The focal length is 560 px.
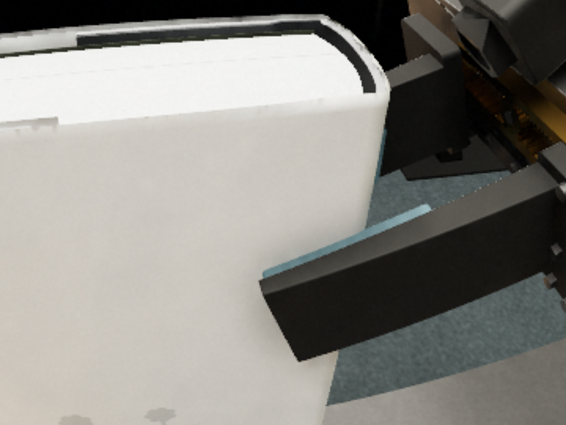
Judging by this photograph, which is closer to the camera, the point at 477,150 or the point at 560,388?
the point at 560,388

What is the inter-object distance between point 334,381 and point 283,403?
2.810 ft

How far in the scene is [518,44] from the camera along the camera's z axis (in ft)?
0.340

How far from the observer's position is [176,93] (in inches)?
3.85

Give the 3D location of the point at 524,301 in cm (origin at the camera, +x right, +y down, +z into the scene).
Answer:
(51.7, 20.6, 112.5)

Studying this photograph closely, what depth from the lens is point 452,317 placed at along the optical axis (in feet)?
3.585

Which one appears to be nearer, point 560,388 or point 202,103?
point 202,103

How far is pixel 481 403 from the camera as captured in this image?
19.34 inches

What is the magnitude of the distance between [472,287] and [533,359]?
47.7 centimetres

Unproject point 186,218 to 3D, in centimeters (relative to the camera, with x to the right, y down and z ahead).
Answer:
(-1.8, 0.1, 10.1)

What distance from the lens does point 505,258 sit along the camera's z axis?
0.120m

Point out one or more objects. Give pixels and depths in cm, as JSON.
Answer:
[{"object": "white hardcover book", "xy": [102, 351], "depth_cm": 12.3}]

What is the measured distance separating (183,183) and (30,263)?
35 millimetres

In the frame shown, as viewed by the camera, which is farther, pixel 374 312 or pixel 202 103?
pixel 374 312

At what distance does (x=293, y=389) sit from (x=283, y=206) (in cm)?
7.2

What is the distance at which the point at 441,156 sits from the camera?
1.464 m

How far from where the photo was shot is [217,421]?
0.158 metres

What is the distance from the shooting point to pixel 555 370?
517mm
